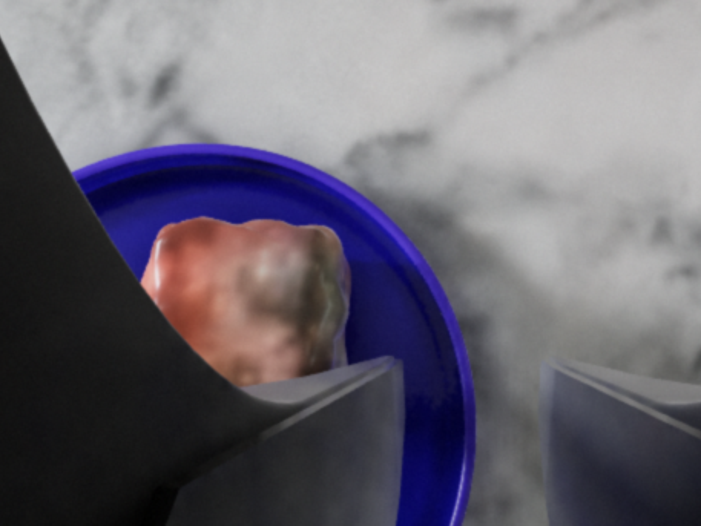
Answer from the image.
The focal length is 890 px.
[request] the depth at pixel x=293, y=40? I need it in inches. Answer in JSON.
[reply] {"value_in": 6.1}
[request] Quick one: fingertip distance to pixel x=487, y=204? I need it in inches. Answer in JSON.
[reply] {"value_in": 1.3}
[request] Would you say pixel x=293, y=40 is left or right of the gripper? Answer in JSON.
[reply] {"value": "left"}
